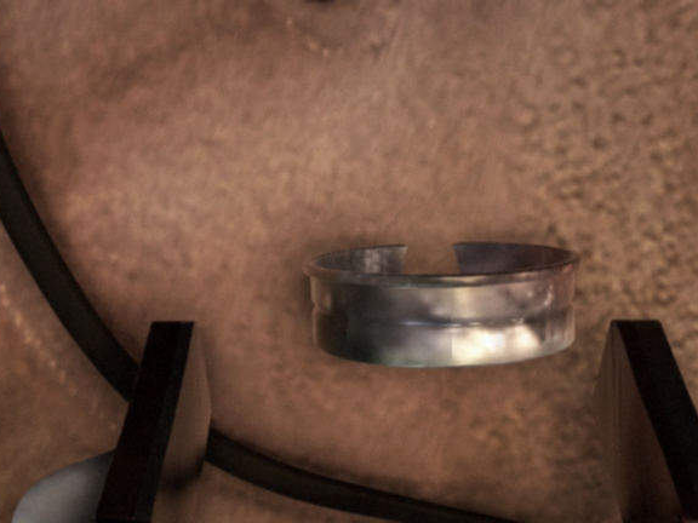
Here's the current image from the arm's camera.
Q1. Could you estimate how far the spot at (575, 156) is from the camera?
A1. Approximately 0.163 m.

Q2. hmm, the spot at (575, 156)... left of my hand or right?
A2. Right.

Q3. Relative to my gripper, is the spot at (550, 383) on the left or the right?
A3. Right.

Q4. Is the fingertip distance to the spot at (18, 338) shorter than 0.044 m?
A4. No.

Q5. How far must I push the gripper forward so the fingertips line up with the spot at (550, 383)?
A5. Approximately 0.008 m.

